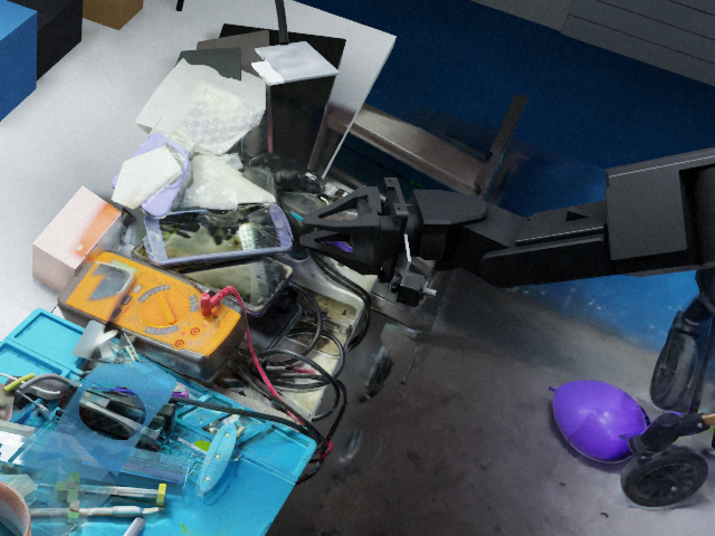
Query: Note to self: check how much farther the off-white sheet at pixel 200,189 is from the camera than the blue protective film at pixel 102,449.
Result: ~0.227 metres.
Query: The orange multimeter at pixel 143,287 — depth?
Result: ~0.971 metres.
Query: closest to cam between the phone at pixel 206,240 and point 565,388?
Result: The phone at pixel 206,240.
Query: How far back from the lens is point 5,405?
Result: ~0.843 metres.
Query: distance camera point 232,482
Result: ~0.862 metres.
